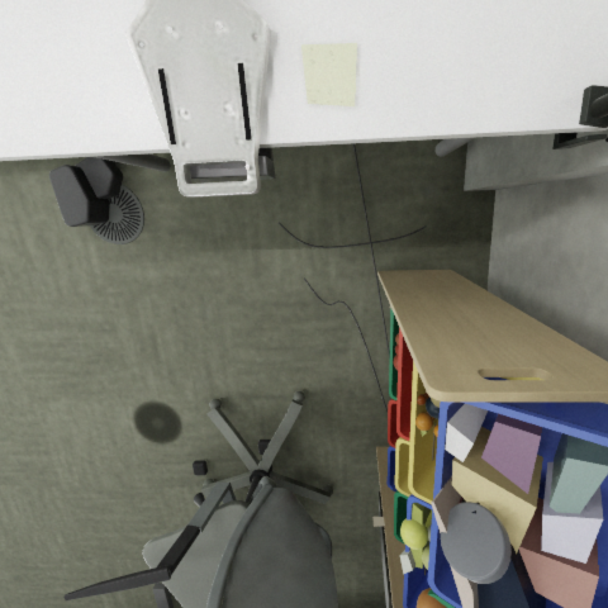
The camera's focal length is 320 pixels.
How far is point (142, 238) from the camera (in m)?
1.277
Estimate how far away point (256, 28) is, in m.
0.424
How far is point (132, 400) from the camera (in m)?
1.491
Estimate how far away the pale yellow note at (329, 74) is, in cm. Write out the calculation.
Real size ≈ 7.3 cm
Edges: (304, 74), (355, 74)
Size in the image = 355 − 304 = 51 px
Depth = focal length × real size ÷ size in the image = 320 × 7.3 ÷ 51 = 45.8 cm
